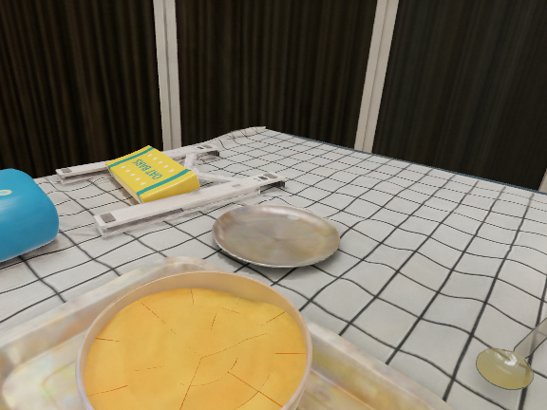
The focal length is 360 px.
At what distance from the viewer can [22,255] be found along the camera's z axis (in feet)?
1.108

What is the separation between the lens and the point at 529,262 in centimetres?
37.4

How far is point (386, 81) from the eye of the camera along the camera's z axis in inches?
37.15

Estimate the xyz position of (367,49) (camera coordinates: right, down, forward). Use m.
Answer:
(0.239, -0.394, 0.918)

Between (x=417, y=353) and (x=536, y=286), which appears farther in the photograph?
(x=536, y=286)

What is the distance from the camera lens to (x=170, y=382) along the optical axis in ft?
0.568

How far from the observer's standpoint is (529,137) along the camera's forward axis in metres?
0.989

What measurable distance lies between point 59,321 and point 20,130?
866 millimetres

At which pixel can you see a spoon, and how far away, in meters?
[512, 363], 0.256 meters

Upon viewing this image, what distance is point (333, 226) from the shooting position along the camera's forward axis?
41.2 cm

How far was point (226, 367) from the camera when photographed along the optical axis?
0.182 meters

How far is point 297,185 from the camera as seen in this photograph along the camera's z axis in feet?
1.823

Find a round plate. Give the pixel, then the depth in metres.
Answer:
[285, 240], 0.393 metres

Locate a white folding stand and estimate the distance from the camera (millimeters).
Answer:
[150,214], 405 millimeters

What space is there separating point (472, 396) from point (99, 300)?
264 mm

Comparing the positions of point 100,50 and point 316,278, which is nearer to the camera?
point 316,278

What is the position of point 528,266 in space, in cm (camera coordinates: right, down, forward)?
(25.4, 6.1, 36.7)

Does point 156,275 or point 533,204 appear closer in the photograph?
point 156,275

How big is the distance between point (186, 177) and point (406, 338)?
0.309 metres

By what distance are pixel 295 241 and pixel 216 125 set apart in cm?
62.3
